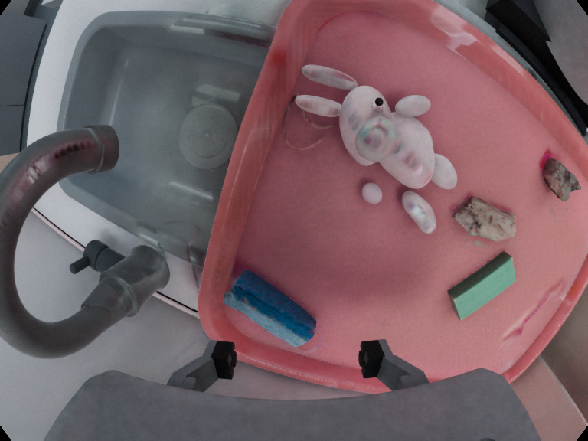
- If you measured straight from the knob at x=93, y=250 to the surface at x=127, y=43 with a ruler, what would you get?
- 204 mm
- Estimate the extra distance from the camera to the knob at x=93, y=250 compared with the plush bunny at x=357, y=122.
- 50 mm
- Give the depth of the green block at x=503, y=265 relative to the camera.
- 142 mm
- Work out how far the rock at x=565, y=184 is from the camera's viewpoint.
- 108 mm
